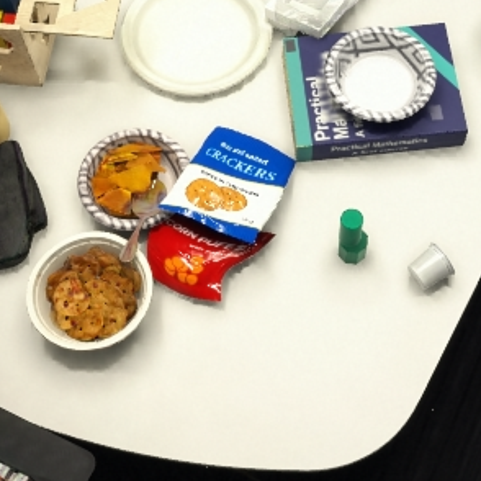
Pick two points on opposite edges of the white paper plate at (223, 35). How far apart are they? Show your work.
Physical span ≈ 22.2 cm
Edges: (119, 33), (271, 33)
Span in the image = 271 − 119 = 152 px
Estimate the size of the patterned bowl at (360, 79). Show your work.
Physical span ≈ 15.2 cm
Edges: (323, 73), (434, 73)
Span in the image = 434 − 323 = 111 px
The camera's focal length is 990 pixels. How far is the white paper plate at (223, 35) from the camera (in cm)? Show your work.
Depth = focal length × physical span / span in the image = 990 × 22.2 / 152 = 144.6 cm
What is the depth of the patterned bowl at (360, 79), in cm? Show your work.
Depth = focal length × physical span / span in the image = 990 × 15.2 / 111 = 135.6 cm
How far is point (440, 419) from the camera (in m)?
1.955
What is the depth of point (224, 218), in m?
1.264
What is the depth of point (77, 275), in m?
1.267
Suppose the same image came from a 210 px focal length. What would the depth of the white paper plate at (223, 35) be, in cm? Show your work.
Depth = focal length × physical span / span in the image = 210 × 22.2 / 152 = 30.7 cm
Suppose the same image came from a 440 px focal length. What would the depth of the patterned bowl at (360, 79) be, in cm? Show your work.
Depth = focal length × physical span / span in the image = 440 × 15.2 / 111 = 60.3 cm
